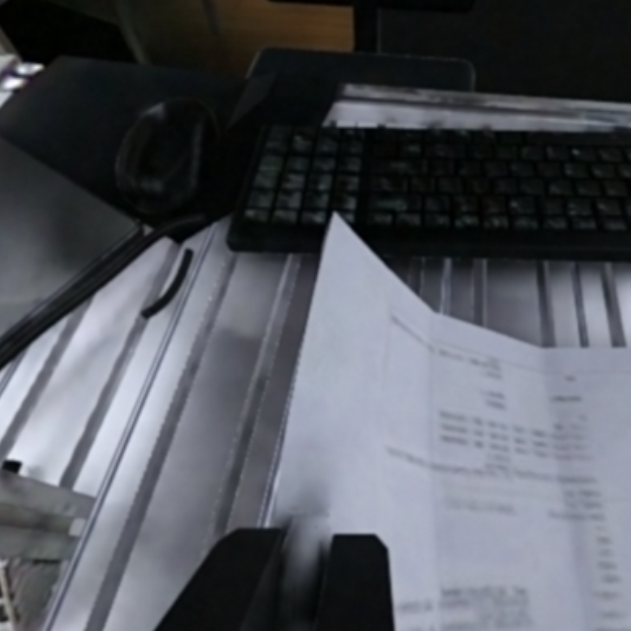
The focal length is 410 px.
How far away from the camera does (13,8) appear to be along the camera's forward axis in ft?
3.56

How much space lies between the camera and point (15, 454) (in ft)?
0.73

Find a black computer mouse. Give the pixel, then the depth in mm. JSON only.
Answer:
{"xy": [189, 130], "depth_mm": 307}

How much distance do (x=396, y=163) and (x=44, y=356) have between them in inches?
9.78

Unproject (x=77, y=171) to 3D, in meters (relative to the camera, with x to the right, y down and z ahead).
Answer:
(-0.172, -0.102, 0.346)

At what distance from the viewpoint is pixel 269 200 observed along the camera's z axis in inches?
10.89

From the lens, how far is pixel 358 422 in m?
0.13

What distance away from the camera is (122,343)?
0.833 feet

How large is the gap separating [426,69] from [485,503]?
950 millimetres

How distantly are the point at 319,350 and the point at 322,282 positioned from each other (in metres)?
0.02

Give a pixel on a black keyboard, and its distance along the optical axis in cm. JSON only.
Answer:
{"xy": [604, 171], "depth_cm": 26.4}

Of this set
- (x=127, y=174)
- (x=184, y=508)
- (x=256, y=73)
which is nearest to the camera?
(x=184, y=508)

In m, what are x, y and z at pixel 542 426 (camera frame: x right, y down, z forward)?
(0.112, 0.055, 0.180)

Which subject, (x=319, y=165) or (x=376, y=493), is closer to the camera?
(x=376, y=493)

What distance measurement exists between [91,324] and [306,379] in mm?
198

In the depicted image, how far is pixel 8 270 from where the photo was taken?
28.3 cm

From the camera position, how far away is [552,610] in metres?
0.14

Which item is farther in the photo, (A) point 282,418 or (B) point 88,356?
(B) point 88,356

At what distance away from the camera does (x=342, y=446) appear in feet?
0.38
